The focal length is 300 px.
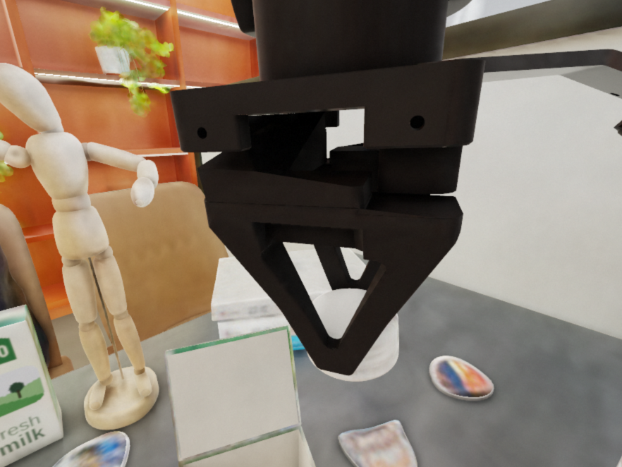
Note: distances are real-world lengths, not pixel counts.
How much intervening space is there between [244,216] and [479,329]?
1.574 feet

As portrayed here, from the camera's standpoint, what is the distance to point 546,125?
450mm

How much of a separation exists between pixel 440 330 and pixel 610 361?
193mm

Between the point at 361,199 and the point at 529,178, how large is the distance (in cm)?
52.1

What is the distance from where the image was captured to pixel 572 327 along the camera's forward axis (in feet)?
1.512

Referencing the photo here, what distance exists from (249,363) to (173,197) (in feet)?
2.910

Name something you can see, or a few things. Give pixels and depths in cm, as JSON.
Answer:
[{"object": "flat fan-shaped trinket", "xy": [393, 458], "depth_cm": 26.7}]

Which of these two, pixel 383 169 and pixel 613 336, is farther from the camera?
pixel 613 336

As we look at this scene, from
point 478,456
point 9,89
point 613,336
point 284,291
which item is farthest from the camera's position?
point 613,336

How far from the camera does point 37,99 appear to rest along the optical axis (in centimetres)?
21.3

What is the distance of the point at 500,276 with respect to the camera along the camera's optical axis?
1.756ft

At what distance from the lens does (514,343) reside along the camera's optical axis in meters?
0.425

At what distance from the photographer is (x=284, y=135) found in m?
0.107

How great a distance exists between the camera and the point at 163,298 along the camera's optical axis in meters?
0.920

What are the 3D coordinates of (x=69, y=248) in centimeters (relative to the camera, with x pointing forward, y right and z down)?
(25.0, -20.8, 1.3)

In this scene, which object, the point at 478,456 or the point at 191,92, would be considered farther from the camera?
the point at 478,456

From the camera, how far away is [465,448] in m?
0.282

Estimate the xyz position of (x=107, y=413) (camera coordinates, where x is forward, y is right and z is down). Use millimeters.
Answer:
(288, -202, 178)
